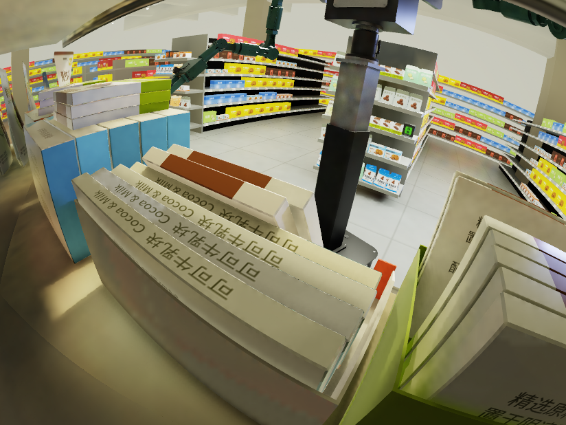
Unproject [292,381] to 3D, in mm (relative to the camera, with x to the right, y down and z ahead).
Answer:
(2, 46, 64)

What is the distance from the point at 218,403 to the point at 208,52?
1.15 meters

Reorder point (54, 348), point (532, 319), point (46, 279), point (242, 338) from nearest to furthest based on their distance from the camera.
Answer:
point (532, 319), point (242, 338), point (54, 348), point (46, 279)

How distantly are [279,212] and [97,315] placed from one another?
0.472 ft

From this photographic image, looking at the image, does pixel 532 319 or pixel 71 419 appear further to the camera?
pixel 71 419

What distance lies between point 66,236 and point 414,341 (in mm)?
239

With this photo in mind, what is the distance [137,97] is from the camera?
0.20 m

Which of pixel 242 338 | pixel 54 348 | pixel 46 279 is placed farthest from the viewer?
pixel 46 279

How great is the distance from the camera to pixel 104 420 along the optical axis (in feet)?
0.28

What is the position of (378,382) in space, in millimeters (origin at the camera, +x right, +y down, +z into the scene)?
(32, 59, 76)

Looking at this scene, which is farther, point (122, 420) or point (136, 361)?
point (136, 361)

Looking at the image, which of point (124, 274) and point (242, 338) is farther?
point (124, 274)

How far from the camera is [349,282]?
0.08m

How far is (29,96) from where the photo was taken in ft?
0.97

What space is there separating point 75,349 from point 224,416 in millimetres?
100

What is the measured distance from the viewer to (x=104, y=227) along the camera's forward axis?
4.28 inches

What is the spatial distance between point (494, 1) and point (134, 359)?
3.232 ft

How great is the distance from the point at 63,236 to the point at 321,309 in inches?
8.06

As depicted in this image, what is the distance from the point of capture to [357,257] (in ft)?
4.20

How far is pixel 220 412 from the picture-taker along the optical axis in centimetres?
10.6

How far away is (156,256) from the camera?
82 mm

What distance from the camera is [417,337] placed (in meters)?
0.10

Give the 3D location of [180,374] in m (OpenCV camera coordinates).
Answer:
(-0.057, 0.087, 0.121)
